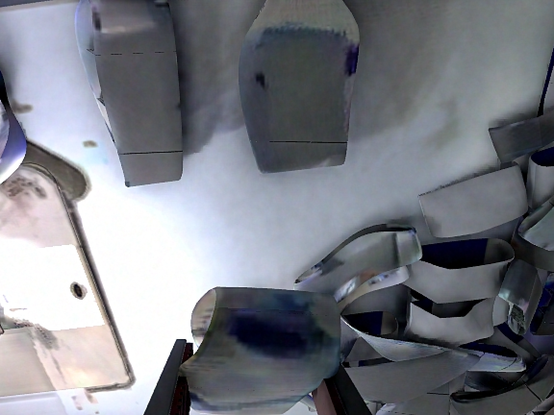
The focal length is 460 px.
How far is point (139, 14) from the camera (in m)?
0.19
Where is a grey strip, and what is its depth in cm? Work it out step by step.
Pixel: (470, 203)
Edges: (466, 180), (485, 229)
Apparent size = √((485 - 466)² + (229 - 180)²) = 53 px
Actual size ≈ 3.0 cm
Depth = focal length · actual size / apparent size = 460 · 3.0 / 53 = 26.0 cm
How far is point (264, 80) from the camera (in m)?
0.21
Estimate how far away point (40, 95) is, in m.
0.23
